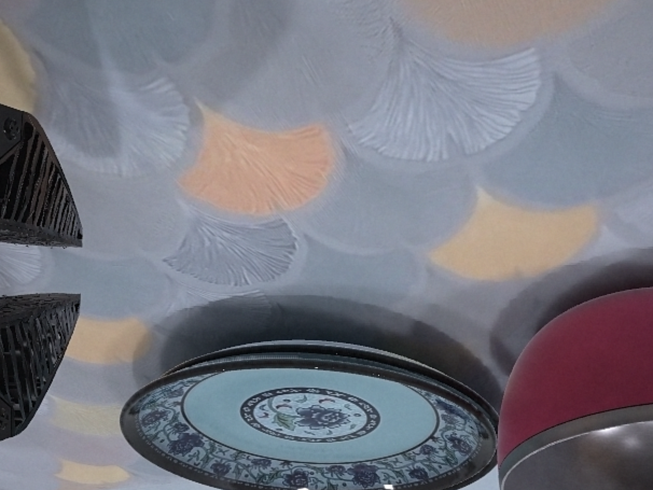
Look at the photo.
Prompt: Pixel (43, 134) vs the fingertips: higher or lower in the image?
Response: higher

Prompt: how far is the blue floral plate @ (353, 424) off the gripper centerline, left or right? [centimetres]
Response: right: 7.2

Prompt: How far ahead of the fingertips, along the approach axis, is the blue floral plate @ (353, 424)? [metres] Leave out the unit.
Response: 0.163

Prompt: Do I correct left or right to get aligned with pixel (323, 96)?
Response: right

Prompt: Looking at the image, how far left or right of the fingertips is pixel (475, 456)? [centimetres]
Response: right: 13.2

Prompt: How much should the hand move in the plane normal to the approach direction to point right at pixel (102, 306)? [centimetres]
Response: left: 3.5 / down: 1.7

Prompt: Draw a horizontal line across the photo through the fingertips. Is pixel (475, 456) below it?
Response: yes

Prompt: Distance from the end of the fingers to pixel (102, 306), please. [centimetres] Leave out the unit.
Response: 11.0

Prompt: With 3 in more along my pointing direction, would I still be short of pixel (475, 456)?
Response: yes

